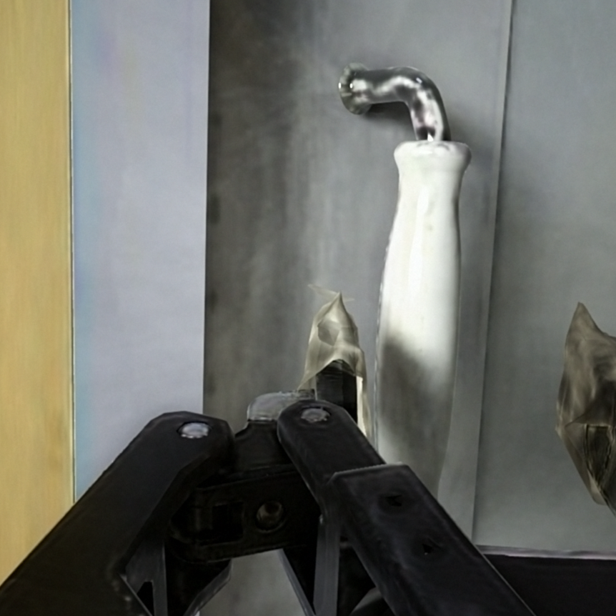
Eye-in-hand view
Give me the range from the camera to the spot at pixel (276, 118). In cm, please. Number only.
18.4
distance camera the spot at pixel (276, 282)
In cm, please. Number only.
19.0
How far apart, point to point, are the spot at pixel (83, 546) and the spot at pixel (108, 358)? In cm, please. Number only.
5.3
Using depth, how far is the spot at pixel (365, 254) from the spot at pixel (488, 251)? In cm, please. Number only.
5.8
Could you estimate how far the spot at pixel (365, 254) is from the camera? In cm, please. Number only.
21.0
